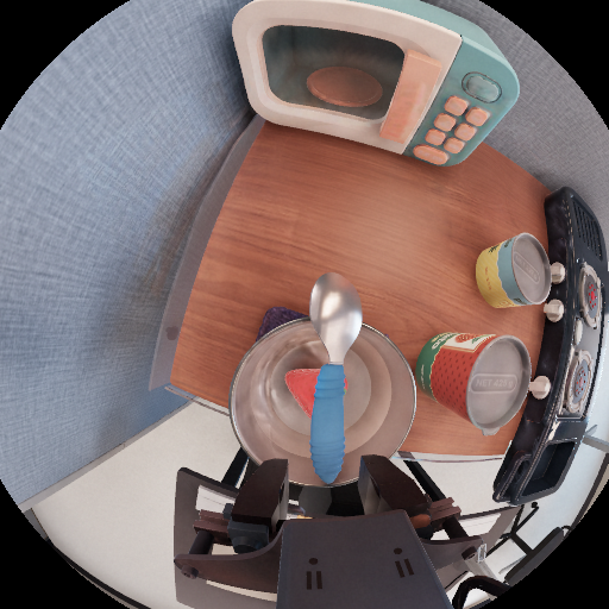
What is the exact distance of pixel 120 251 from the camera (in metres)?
0.181

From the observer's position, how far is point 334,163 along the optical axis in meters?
0.211

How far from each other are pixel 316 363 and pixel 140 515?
69.71 inches

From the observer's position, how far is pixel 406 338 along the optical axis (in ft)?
0.651

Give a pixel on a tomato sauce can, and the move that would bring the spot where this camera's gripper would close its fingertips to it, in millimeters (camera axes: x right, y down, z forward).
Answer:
(456,374), offset (90, -38, 31)

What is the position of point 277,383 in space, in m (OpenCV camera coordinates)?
(-0.021, 0.062, 0.183)

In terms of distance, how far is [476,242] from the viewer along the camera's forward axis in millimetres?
204

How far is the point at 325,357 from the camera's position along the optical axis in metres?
0.184

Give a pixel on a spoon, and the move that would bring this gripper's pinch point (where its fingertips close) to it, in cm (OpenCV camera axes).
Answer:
(341, 300), offset (1.1, -8.6, 2.9)

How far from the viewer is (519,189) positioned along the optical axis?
209mm

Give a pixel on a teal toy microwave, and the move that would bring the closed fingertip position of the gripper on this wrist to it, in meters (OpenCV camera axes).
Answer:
(391, 68), offset (0.059, -0.268, 0.014)

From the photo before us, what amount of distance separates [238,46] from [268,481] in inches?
11.43

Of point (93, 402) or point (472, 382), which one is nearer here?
point (472, 382)

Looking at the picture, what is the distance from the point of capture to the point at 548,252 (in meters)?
0.197

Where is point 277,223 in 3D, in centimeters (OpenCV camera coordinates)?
(-2.4, -7.3, 20.7)

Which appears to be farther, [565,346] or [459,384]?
[565,346]

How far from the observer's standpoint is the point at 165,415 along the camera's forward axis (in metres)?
0.477

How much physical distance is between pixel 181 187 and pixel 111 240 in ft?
0.314

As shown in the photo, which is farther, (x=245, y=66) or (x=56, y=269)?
(x=245, y=66)

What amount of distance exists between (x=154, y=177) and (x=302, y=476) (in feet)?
0.902

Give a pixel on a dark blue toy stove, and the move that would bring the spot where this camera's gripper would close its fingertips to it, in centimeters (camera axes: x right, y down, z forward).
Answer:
[570,311], offset (29.6, -7.6, 5.4)
